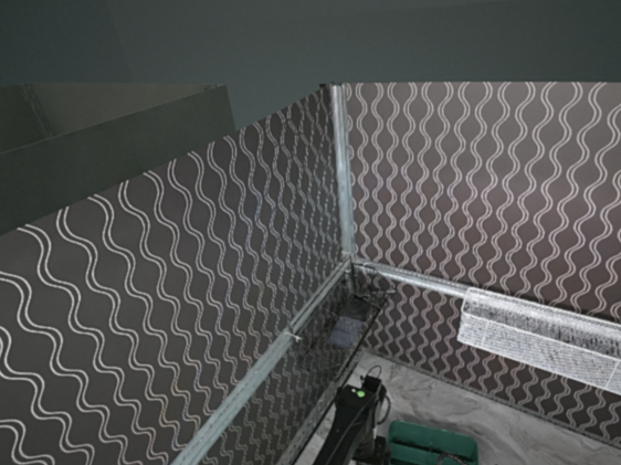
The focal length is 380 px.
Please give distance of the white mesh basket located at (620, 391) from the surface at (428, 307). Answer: About 502 millimetres
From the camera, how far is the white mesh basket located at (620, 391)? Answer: About 816 millimetres
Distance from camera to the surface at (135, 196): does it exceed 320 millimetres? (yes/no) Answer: Yes
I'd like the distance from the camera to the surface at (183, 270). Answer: About 636 millimetres
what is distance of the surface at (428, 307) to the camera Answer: About 1187 millimetres
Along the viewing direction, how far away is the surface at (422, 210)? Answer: About 1034 millimetres
